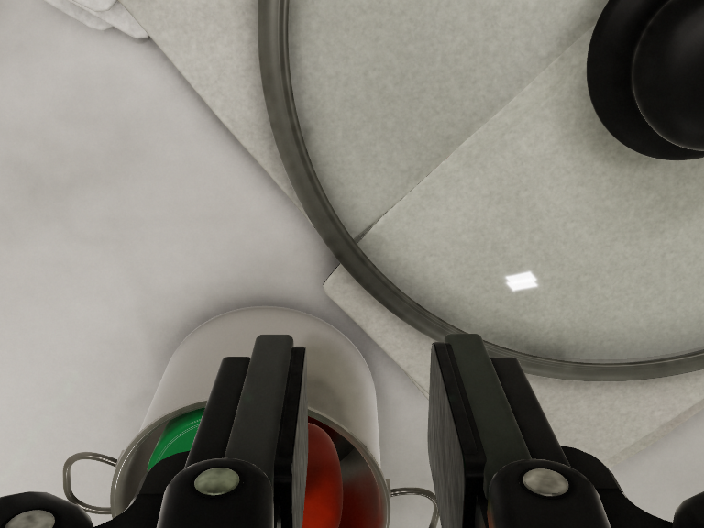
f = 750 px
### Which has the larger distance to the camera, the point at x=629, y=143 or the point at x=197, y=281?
the point at x=197, y=281

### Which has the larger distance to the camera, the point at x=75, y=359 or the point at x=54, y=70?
the point at x=75, y=359

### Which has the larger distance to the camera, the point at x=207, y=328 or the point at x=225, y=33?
the point at x=207, y=328

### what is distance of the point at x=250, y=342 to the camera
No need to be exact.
around 26 centimeters

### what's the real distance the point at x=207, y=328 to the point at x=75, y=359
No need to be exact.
around 6 centimeters

